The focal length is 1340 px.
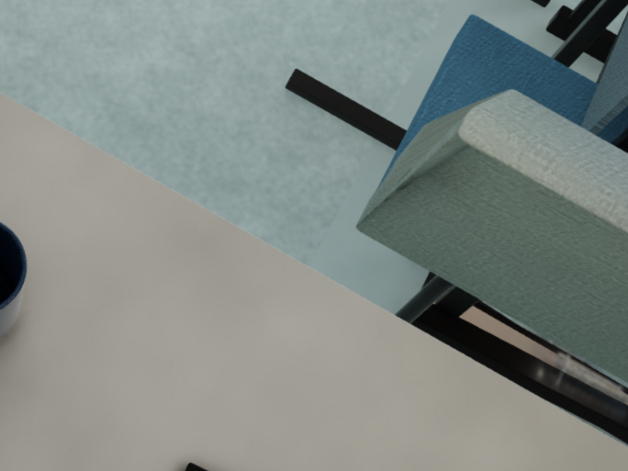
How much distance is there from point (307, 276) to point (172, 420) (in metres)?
0.173

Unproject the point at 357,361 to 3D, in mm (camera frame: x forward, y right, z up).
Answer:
(1141, 37, -106)

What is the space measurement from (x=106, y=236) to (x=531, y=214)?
16.74 inches

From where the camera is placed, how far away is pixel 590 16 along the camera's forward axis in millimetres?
1606

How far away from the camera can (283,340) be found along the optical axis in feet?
3.709

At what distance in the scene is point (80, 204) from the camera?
1.126 m

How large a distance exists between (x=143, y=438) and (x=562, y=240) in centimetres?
47.9

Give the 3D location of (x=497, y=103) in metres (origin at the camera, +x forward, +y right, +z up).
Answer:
(1.193, 0.162, 0.117)

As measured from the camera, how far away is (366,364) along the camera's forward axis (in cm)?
114.2

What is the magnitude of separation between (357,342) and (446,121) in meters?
0.302

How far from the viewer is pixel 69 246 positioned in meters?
1.111

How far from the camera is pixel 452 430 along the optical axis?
3.745ft

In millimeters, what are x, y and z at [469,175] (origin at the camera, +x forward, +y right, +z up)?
(1296, 149, 57)

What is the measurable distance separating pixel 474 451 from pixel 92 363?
12.90 inches

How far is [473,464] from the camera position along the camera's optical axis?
1.136 m

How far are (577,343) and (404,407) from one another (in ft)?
1.399

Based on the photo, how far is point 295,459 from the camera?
3.603 ft

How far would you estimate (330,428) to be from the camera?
3.658 ft
